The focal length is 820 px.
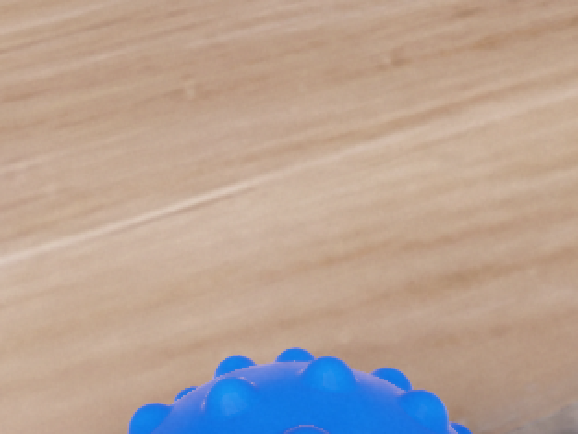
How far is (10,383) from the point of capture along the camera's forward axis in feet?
0.59

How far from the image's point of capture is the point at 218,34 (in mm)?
248

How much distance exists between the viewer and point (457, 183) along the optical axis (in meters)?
0.22

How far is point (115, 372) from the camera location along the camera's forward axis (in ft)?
0.60

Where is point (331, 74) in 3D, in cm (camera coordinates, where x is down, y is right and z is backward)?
(-4.2, 1.2, -24.2)

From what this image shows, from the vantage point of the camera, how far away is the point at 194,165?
0.717 feet

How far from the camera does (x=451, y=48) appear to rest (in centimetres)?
25.2

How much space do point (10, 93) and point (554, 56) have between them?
16.2cm

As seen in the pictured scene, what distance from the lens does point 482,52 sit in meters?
0.25

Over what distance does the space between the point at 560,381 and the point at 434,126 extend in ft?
0.26

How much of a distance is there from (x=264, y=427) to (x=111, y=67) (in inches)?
6.49

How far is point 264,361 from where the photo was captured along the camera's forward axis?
188mm

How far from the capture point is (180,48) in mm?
243

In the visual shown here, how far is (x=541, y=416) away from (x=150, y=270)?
0.10m

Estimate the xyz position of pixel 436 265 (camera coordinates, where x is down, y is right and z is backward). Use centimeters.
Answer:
(1.2, 3.6, -20.7)

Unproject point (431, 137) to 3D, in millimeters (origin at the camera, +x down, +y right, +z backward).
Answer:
(-22, 39, -231)

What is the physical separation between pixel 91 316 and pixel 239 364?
83 mm
